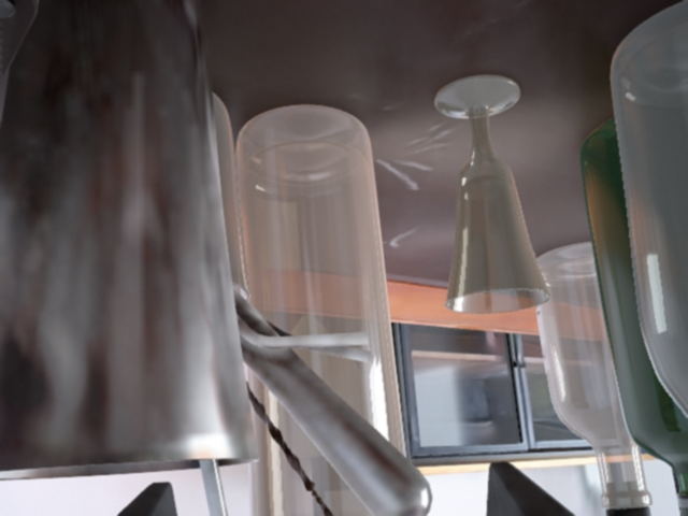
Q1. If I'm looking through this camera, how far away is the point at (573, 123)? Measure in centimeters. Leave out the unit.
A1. 40.4

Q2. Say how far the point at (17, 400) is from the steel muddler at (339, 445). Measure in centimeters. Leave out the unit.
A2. 13.3

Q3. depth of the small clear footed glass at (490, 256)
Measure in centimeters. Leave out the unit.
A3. 32.2

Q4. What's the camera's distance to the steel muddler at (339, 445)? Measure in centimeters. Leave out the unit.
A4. 28.6

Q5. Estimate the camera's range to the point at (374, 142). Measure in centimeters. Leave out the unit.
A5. 41.6

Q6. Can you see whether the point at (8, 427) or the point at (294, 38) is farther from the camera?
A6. point at (294, 38)

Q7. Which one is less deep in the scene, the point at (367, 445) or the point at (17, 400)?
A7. point at (17, 400)

